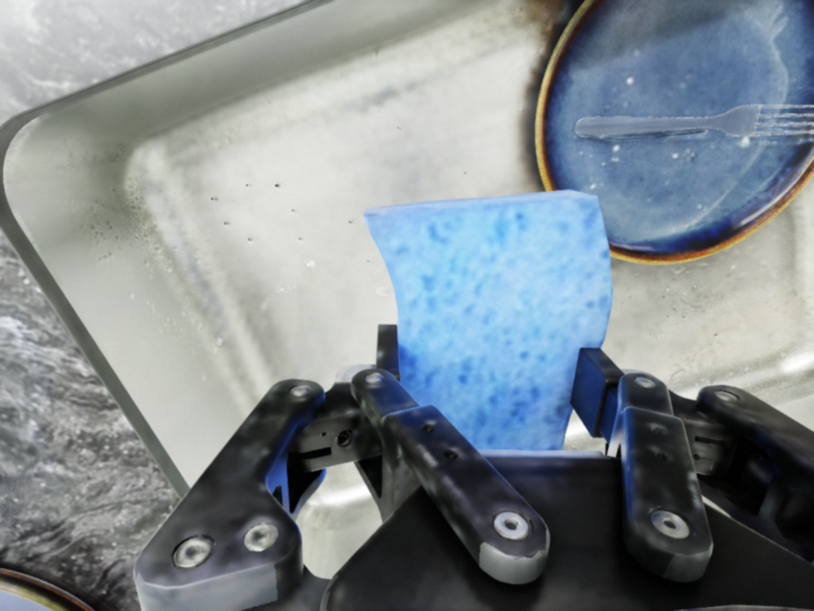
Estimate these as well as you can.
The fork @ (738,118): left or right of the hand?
For the fork @ (738,118), it's right.

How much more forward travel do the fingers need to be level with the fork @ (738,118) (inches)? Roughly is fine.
8 inches from the fingertips.

